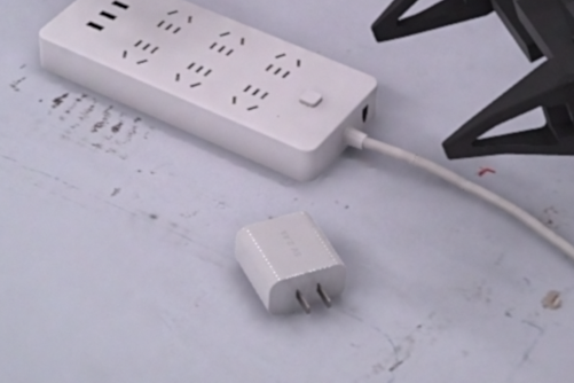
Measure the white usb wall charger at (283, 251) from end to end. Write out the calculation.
Physical size ≈ 5.7 cm
Edge pixels: (265, 220), (316, 304)
Apparent size = √((316 − 265)² + (304 − 220)²) = 98 px
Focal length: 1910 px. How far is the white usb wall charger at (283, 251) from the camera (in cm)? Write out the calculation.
Depth = focal length × physical size / apparent size = 1910 × 5.7 / 98 = 111.1 cm
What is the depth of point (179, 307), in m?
1.094
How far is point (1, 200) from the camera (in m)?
1.164
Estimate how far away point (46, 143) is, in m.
1.205
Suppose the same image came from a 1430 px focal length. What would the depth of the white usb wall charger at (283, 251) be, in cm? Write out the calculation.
Depth = focal length × physical size / apparent size = 1430 × 5.7 / 98 = 83.2 cm
